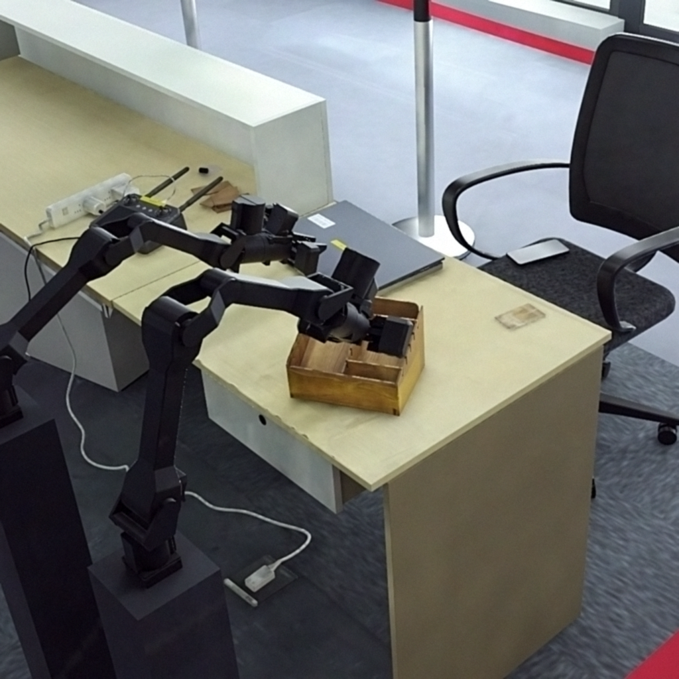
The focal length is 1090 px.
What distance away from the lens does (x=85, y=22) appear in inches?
118.43

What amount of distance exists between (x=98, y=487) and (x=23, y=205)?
0.767m

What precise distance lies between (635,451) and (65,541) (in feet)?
5.079

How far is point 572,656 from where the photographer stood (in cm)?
234.4

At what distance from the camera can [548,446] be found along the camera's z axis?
6.706 ft

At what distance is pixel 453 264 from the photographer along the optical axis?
7.486 feet

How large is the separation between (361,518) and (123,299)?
87.5 centimetres

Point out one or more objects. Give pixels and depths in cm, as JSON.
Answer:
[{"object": "smartphone", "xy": [536, 256], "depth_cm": 282.6}, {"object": "white power strip", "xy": [115, 189], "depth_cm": 260.6}, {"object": "card", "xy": [519, 318], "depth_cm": 209.2}, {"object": "drawer", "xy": [319, 476], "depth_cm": 185.8}]

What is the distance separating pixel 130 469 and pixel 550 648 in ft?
4.029

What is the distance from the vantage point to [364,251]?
2.299 metres

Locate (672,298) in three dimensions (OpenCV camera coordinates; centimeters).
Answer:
(80.9, -9.9, 265.7)

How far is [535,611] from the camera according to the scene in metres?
2.278

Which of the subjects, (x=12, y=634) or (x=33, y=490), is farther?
(x=12, y=634)

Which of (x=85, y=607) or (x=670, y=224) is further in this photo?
(x=670, y=224)

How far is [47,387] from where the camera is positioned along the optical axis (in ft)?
10.790

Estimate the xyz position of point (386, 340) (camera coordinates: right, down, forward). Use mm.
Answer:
(74, 2, 1730)

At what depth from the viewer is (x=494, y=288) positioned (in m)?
2.193

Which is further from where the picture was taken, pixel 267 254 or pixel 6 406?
pixel 267 254
